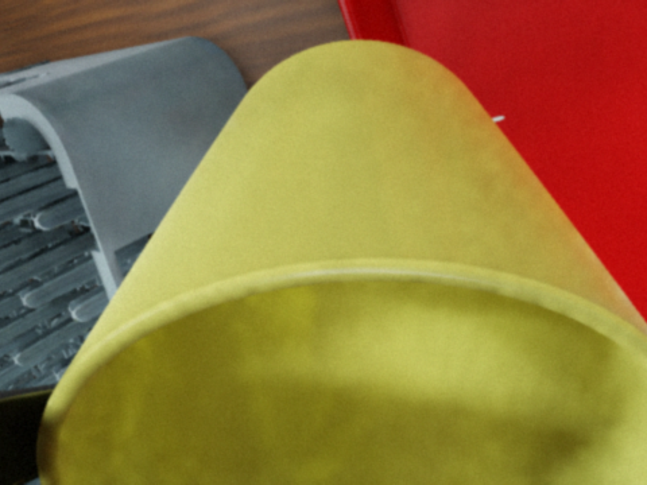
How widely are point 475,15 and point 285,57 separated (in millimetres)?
101

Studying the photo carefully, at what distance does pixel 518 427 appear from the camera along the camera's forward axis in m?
0.106

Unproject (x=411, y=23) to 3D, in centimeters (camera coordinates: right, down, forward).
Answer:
(3.5, -8.7, 24.7)

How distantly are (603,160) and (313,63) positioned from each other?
0.155m

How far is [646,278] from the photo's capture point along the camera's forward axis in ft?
0.763

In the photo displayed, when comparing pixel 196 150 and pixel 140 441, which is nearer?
pixel 140 441

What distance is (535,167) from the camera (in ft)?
0.790

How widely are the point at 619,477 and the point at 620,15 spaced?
168 millimetres

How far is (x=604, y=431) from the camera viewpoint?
0.088 meters

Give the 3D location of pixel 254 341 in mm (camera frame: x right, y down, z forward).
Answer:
(-14, 20, 127)

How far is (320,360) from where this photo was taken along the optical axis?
0.434 feet

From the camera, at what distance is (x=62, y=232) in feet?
1.586

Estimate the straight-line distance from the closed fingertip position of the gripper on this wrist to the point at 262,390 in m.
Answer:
0.031

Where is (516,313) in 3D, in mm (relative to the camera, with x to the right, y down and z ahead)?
(36, 13, 115)

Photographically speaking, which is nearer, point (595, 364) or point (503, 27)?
point (595, 364)

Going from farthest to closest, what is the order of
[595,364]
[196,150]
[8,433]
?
[196,150]
[595,364]
[8,433]

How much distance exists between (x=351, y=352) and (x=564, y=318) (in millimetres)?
50

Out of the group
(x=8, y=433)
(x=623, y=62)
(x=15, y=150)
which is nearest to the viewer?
(x=8, y=433)

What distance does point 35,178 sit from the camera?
411mm

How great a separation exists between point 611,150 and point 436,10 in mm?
84

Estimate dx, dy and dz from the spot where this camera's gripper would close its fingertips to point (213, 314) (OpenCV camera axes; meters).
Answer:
(-0.027, -0.014, 0.024)

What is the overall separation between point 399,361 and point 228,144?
6.4 cm

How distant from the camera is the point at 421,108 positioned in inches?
3.41

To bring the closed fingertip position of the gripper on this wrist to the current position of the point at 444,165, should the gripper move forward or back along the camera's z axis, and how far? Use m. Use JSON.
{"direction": "back", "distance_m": 0.026}

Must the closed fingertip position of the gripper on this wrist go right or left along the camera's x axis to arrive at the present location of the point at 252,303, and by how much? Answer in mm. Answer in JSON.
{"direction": "left", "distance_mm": 21}

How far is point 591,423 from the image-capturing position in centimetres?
9.1

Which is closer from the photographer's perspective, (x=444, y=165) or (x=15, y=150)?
(x=444, y=165)
